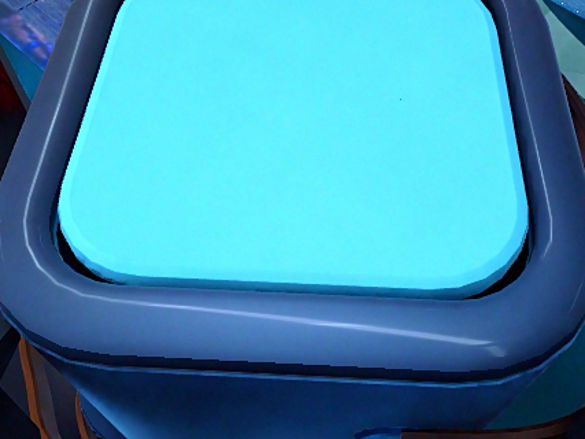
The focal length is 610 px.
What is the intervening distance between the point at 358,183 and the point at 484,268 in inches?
0.81

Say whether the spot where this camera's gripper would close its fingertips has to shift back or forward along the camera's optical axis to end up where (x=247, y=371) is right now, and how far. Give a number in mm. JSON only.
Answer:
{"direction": "back", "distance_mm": 23}

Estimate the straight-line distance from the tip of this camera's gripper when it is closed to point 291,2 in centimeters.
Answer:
5.6

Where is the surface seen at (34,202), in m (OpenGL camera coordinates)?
(-0.036, 0.002, -0.085)

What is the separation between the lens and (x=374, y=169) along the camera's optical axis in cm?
8.7

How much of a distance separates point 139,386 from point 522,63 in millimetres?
76

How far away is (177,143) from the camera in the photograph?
3.54 inches

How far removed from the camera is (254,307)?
0.248 feet

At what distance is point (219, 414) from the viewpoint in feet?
0.302

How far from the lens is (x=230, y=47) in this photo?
3.97 inches

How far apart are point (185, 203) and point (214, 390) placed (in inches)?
1.00

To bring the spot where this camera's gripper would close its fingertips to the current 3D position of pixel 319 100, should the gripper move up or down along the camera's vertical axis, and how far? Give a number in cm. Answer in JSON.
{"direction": "up", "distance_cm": 3.6}

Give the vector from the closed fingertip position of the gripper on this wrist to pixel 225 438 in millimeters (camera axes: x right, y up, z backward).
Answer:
(-13, -20, -6)

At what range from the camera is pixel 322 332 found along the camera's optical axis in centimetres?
7.4

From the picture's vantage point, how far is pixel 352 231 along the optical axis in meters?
0.081

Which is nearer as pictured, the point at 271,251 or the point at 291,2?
the point at 271,251

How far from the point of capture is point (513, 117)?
3.74 inches

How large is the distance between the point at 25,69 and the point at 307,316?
38.4 centimetres

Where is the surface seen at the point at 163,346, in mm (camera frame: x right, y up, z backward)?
(-16, -15, -74)

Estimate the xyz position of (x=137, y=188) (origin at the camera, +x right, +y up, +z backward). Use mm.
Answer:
(-22, 4, -86)

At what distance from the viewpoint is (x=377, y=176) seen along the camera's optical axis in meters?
0.086

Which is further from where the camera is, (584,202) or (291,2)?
(291,2)

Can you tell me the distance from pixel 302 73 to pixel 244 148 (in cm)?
1.8
